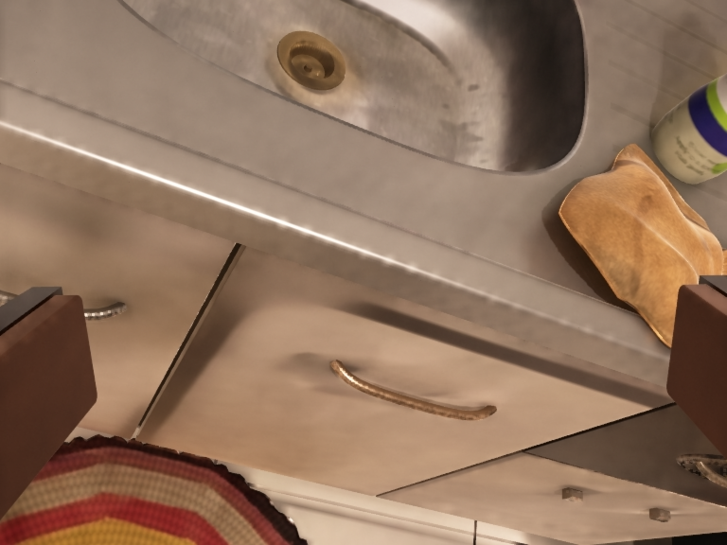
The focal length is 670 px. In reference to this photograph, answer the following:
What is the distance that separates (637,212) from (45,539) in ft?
2.989

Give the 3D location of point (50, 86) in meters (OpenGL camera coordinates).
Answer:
(-0.169, 0.101, -0.362)

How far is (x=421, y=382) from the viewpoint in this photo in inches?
22.23

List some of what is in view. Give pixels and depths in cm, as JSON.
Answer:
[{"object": "orange cloth", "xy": [638, 237], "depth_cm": 44.3}]

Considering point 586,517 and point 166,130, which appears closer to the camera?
point 166,130

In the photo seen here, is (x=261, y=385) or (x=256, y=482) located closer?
(x=261, y=385)

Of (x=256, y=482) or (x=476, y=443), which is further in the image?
(x=256, y=482)

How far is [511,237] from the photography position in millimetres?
453

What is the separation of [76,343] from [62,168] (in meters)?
0.294

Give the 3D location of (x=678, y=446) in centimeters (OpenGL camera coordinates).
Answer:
(28.8, -15.9, -61.3)

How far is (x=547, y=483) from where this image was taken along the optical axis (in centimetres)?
79.4

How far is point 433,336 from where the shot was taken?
48.1cm

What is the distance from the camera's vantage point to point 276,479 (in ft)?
3.683

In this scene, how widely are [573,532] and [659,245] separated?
2.398 feet

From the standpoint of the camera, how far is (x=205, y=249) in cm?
41.7

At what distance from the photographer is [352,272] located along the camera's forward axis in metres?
0.394

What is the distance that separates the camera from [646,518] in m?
0.878

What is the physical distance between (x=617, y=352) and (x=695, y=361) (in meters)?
0.380
